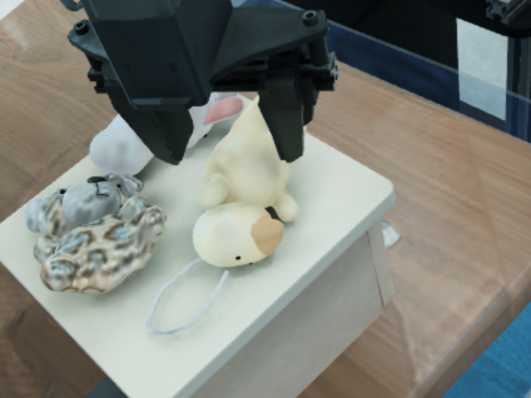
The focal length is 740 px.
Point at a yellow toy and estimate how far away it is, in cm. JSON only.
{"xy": [239, 234], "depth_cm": 30.9}
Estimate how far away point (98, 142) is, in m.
0.357
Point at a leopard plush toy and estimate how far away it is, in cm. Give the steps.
Location: (122, 224)
Edges: (35, 256), (164, 211)
Apparent size = sqrt((164 - 35)^2 + (256 - 211)^2) = 137 px
True size ≈ 6.3 cm
Depth = focal length * true size / apparent size = 740 * 6.3 / 137 = 34.0 cm
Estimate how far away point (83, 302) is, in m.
0.336
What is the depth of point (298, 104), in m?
0.272
